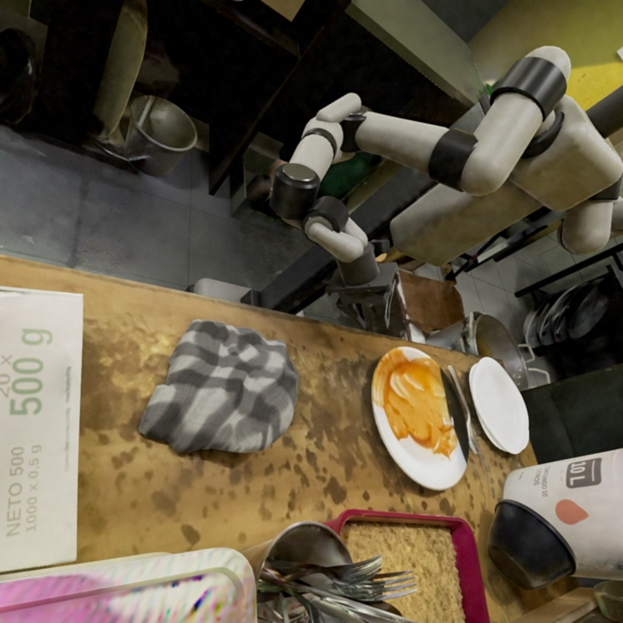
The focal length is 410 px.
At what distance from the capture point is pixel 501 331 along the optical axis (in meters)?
2.085

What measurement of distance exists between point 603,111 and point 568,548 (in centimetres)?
72.2

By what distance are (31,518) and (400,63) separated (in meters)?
2.392

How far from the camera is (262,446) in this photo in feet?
1.688

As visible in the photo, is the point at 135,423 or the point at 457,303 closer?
the point at 135,423

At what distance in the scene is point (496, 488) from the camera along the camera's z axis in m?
0.854

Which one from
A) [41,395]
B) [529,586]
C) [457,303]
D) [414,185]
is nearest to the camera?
[41,395]

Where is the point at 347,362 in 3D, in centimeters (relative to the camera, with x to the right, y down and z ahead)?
(6.6, 9.2, 74.2)

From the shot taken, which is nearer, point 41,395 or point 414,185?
point 41,395

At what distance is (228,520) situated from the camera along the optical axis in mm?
504

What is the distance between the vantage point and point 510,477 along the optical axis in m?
0.878

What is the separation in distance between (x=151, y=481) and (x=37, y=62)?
1599 millimetres

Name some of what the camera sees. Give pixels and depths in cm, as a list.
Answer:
- grey checked cloth (202,383): 51.7 cm
- magenta tub (466,569): 63.4 cm
- plate (415,433): 76.4 cm

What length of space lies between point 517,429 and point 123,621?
95.6 cm

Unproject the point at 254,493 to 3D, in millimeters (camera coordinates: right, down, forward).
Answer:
(-75, 239, 537)

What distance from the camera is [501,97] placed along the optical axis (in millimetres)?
649

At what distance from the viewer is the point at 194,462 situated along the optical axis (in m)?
0.508

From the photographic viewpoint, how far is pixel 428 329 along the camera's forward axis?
7.018ft
